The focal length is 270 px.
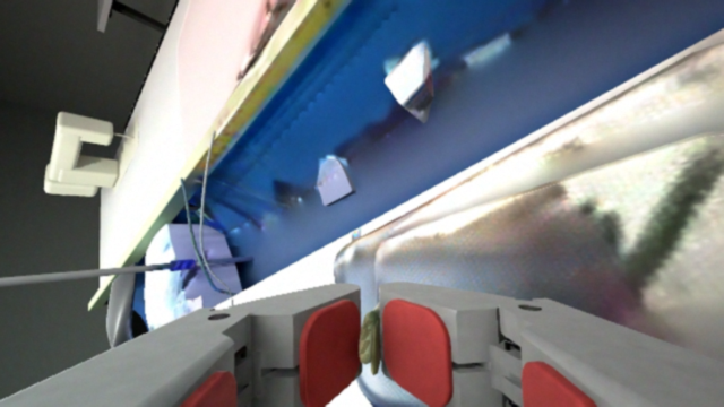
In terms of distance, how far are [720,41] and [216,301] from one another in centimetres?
88.3

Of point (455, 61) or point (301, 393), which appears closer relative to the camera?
point (301, 393)

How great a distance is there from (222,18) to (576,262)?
0.703m

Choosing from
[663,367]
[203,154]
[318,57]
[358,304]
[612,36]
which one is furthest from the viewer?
[203,154]

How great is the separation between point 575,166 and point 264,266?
0.826 metres

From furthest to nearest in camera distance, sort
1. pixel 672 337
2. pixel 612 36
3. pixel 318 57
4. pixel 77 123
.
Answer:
pixel 77 123, pixel 318 57, pixel 612 36, pixel 672 337

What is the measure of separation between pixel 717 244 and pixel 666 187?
3.4 cm

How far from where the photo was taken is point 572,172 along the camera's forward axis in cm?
18.3

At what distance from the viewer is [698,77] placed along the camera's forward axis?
0.152 metres

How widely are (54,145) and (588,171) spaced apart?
1.642 m

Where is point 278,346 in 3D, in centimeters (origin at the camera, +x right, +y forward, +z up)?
(-2.5, 8.1, -4.4)

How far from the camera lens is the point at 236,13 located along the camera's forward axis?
19.64 inches

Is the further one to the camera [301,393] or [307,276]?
[307,276]

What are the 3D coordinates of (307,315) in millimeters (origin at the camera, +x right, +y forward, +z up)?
(-18, 87, -37)

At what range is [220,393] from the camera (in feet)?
0.167

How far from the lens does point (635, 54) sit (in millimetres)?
347

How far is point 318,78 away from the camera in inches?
20.01

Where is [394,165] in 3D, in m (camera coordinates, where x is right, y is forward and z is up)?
(0.067, 0.555, 0.079)

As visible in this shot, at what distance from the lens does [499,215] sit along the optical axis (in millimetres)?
193

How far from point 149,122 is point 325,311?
51.04 inches

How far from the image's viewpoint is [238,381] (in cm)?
7.3

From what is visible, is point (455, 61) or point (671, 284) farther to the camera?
point (455, 61)

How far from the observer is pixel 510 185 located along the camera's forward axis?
0.673 ft
